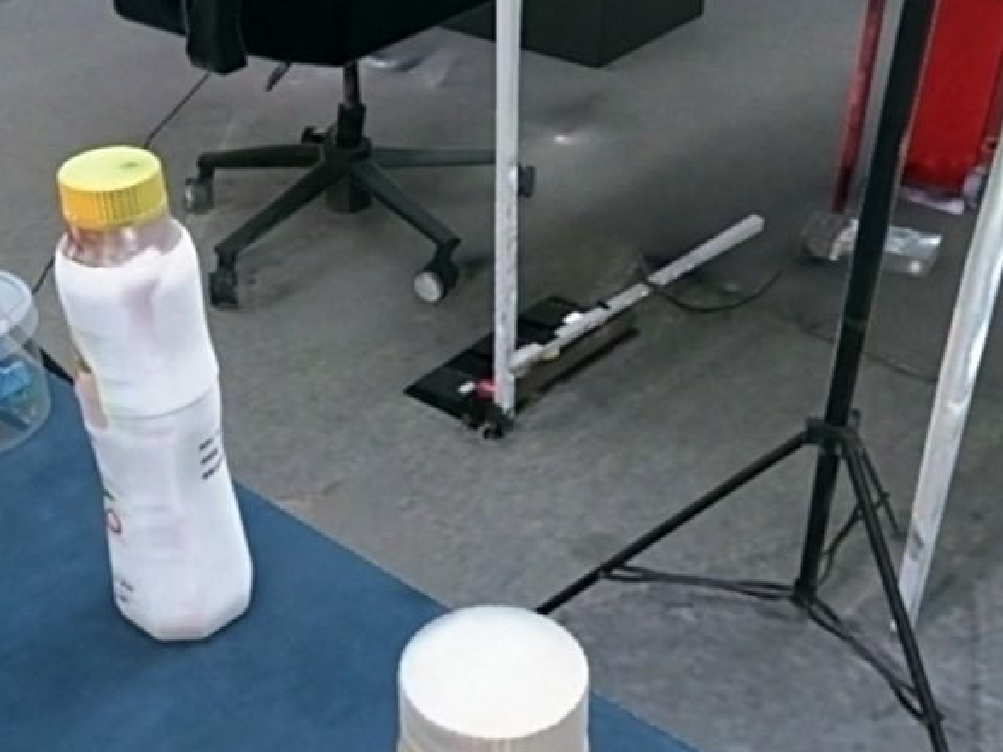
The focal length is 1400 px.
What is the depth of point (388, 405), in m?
2.09
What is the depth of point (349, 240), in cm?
250.9
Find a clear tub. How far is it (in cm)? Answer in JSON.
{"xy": [9, 395], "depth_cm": 75.7}
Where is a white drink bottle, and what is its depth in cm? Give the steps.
Pixel: (139, 423)
Edges: (90, 436), (220, 413)
Span in pixels = sqrt((220 - 90)^2 + (436 - 413)^2) = 132 px
Physical span: about 5.5 cm
Distance = focal length * physical span / span in pixels = 1400 * 5.5 / 132 = 58.3 cm
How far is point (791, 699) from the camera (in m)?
1.59
